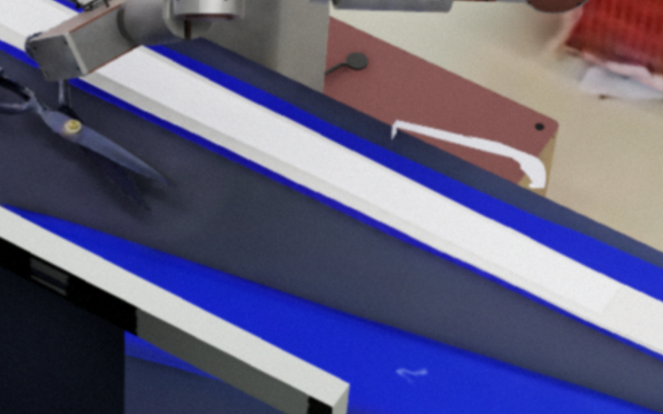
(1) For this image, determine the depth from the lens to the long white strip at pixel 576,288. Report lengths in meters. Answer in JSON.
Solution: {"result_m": 2.50}
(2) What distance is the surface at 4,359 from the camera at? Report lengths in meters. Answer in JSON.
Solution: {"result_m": 1.77}
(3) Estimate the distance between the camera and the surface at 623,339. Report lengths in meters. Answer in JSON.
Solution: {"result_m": 2.47}
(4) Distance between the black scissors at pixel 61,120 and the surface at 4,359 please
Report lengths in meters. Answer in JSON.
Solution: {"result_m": 0.80}
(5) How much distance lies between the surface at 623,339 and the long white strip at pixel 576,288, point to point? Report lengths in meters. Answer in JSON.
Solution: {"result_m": 0.07}
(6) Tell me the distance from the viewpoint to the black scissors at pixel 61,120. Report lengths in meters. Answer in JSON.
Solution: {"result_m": 2.55}
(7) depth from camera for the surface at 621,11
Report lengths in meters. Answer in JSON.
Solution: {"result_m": 3.65}
